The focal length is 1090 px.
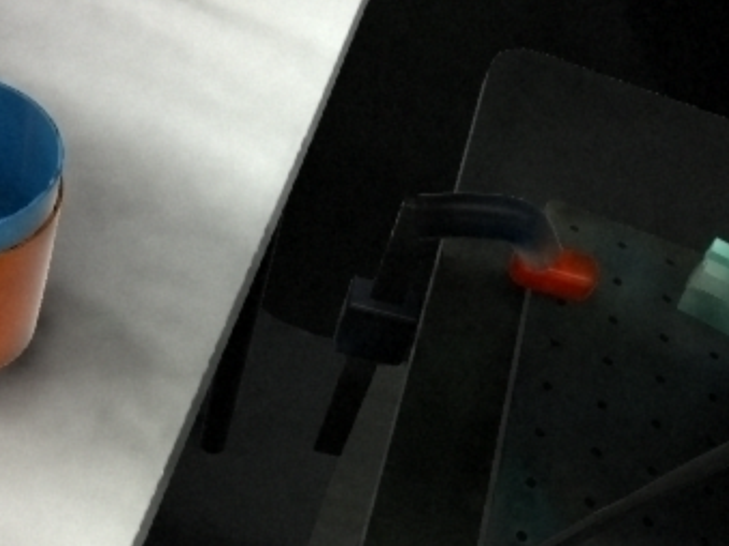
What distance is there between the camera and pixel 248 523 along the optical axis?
58.83 inches

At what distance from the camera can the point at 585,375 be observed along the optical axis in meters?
0.478

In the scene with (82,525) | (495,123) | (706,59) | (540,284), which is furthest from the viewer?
(706,59)

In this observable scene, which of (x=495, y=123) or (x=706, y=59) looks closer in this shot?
(x=495, y=123)

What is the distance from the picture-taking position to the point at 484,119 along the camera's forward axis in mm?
596

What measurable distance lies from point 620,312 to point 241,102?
0.225 meters

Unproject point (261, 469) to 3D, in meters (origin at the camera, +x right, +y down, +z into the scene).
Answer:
(-0.148, 0.283, 1.553)

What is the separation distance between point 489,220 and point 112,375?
0.568 ft

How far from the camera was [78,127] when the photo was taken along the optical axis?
1.770 feet

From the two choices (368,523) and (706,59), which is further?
(706,59)

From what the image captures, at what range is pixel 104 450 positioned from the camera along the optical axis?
430mm

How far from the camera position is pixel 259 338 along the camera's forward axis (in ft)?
5.584

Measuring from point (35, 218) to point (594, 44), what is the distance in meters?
0.983

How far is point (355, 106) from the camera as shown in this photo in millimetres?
1385

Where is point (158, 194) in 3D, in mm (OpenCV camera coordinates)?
(-98, -37, 523)

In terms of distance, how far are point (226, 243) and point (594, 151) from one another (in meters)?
0.217

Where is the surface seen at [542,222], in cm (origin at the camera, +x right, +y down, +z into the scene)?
(7.9, -2.2, 48.1)

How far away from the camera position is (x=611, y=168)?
0.594m

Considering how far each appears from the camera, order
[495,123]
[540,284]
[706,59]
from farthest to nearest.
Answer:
[706,59], [495,123], [540,284]

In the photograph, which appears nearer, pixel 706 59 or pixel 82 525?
pixel 82 525

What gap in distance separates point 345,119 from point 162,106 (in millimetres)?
852

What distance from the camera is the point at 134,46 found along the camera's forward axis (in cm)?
58.7

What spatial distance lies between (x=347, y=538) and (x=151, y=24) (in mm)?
1051
